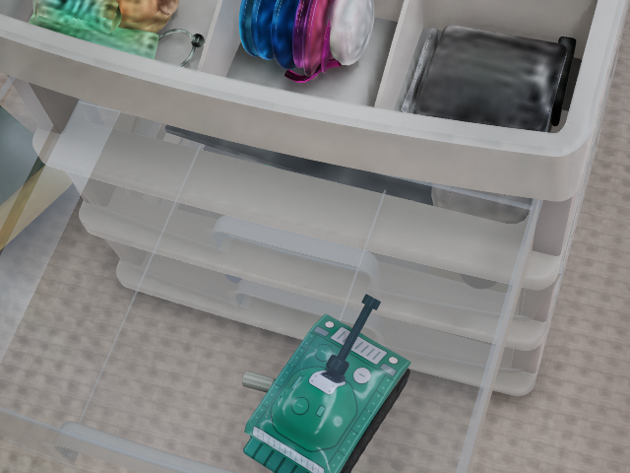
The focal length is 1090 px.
### From this vantage point, how far off is the surface at (x=322, y=36) in inches? No need to be exact.
14

### I'm wondering how far the small green toy at pixel (x=342, y=365) is from the surface at (x=552, y=279). Measure in inches. No need to be exact.
4

### Depth to the small green toy at pixel (x=342, y=365), please. Measure in inches. No need to be exact.
14

### Depth reading at the surface at (x=397, y=149) in inches? No need to be exact.
13

### Can you tell how far the surface at (x=552, y=279) is from the camera in inches? No need to be exact.
15

